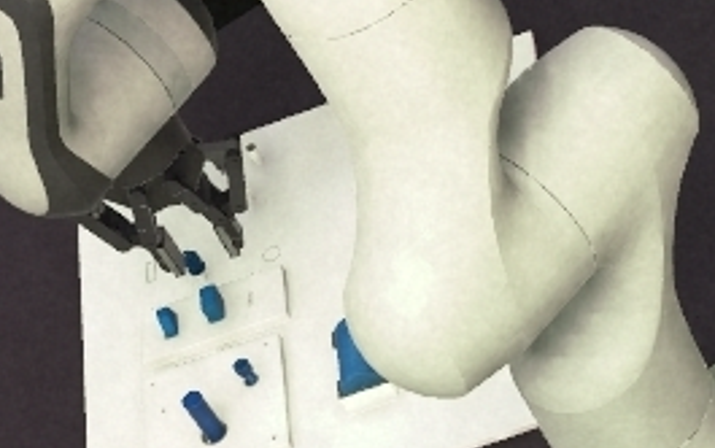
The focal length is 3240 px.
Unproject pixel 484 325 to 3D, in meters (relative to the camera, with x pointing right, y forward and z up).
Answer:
(0.071, 1.824, -0.057)

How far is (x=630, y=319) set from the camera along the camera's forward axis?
1920 mm

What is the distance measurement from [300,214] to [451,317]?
2.122 feet

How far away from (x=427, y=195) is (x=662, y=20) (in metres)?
0.69

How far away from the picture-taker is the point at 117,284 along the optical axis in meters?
2.48

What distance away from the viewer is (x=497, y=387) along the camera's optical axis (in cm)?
226.2

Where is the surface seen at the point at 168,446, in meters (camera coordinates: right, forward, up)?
(-0.136, 2.336, -0.160)

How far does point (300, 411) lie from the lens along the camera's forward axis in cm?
232.0

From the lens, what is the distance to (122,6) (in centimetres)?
210.8

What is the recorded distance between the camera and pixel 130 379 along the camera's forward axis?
240.9 centimetres

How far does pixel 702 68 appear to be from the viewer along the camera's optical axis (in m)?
2.40

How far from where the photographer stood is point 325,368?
2.34 meters

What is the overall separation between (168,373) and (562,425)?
1.637ft

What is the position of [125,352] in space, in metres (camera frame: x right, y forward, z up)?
(-0.173, 2.430, -0.096)

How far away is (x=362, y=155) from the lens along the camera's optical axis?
1.81 meters
